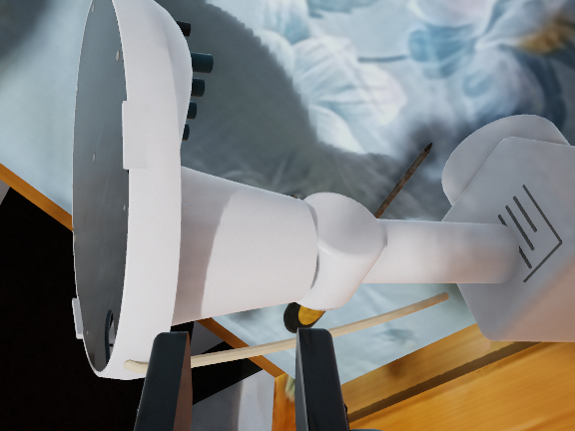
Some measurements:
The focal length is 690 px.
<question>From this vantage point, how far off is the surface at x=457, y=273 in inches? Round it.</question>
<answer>~16 inches</answer>
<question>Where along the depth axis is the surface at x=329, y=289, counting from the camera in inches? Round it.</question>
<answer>~14 inches</answer>
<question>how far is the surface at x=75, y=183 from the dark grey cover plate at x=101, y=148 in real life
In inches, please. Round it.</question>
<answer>~3 inches</answer>
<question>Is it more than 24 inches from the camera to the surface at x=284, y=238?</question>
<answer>no</answer>
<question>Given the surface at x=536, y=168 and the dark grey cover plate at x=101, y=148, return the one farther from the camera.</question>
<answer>the surface at x=536, y=168</answer>
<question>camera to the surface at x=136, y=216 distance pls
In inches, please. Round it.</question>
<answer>~11 inches</answer>
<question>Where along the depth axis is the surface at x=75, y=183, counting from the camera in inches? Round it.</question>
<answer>~17 inches</answer>
